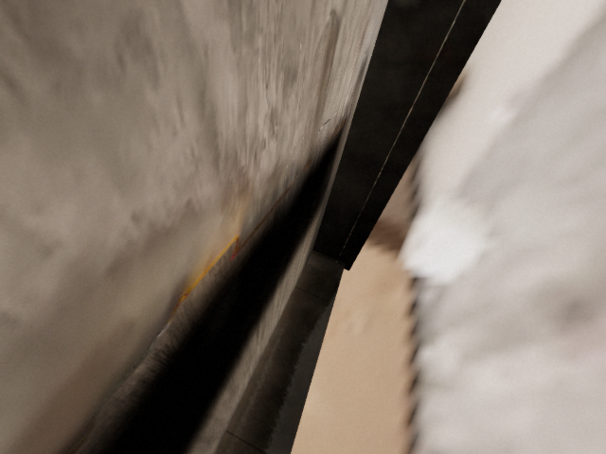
> Are the camera and the point at (x=329, y=304) separated by more than 50 cm?
Yes.
> Please report the distance between the lens and the point at (x=283, y=407). No need to be exact. Tell me briefly.
About 85 cm.
> Roughly how far is the point at (x=329, y=304) from the point at (x=283, y=407) in the actual scene? No need to be exact. Tell me briefly.
About 48 cm, straight-line.
> What's the z-distance of the point at (x=287, y=433) from the camera? No need to be exact. Tell me briefly.
81 cm, roughly.
> Checking: how far is the point at (x=288, y=430) from my camera right now? No need to be exact. Tell me briefly.
Depth: 81 cm.
> What distance is there between the point at (x=291, y=394) and the point at (x=288, y=430)? No need to be exact. Tell me briefly.
I'd say 11 cm.
> Which is farther away in this picture, the point at (x=272, y=403) or the point at (x=302, y=352)? Tell me briefly.
My answer is the point at (x=302, y=352).
> Give me the depth of the point at (x=291, y=394). No need to be exact. Tell me briefly.
The point at (x=291, y=394) sits about 88 cm away.
